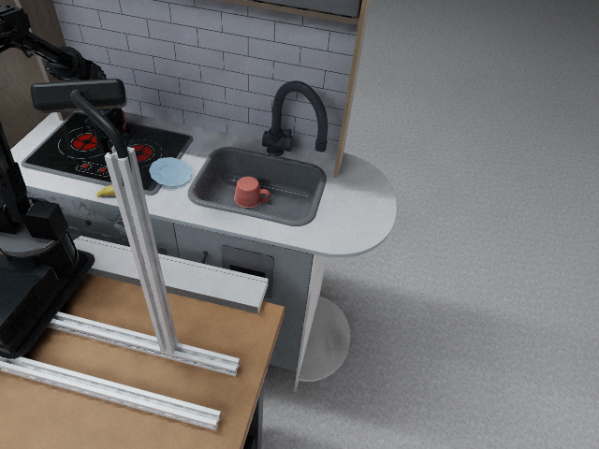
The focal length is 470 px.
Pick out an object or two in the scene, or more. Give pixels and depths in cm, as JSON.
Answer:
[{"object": "red cup", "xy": [254, 196], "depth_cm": 93.9}, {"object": "light blue plate", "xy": [168, 167], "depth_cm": 91.2}]

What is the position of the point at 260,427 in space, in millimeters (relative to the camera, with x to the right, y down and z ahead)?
(-80, 417, 965)

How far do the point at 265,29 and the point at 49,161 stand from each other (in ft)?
1.590

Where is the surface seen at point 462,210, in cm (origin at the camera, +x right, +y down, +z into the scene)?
(60.3, -5.4, 173.1)

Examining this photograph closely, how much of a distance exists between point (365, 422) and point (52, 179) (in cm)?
89.9

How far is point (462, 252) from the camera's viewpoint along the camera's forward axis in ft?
5.203

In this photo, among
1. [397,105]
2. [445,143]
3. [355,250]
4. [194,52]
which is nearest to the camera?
[355,250]

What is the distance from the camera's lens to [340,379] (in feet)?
4.067

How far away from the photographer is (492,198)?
70.36 inches

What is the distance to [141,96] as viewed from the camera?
1.003 meters

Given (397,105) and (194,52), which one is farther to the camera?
(397,105)

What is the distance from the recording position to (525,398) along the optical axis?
1241 mm

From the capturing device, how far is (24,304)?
656mm

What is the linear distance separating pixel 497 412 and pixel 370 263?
554mm

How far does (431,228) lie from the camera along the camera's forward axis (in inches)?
65.05

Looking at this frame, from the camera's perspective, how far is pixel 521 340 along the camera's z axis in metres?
1.363

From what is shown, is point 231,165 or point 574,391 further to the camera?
point 574,391

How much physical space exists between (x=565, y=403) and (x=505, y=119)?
1.375m
